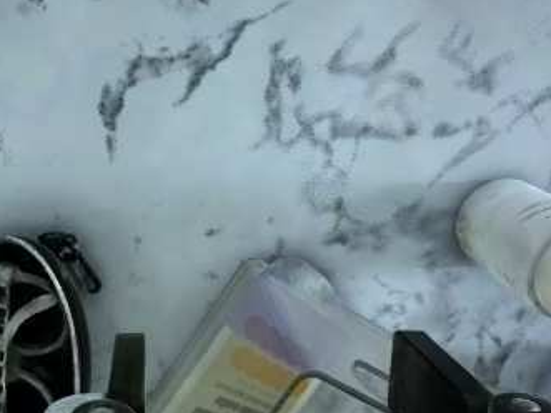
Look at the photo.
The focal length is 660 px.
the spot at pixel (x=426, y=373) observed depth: 0.147 meters
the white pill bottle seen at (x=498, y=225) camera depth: 0.362 meters
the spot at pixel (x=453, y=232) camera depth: 0.405 meters
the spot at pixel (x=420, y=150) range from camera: 0.384 meters
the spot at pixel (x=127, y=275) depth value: 0.369 meters
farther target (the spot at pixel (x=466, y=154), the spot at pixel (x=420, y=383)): the spot at pixel (x=466, y=154)
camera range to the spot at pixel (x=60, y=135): 0.337 meters
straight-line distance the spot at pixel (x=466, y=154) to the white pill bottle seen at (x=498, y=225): 0.049 meters
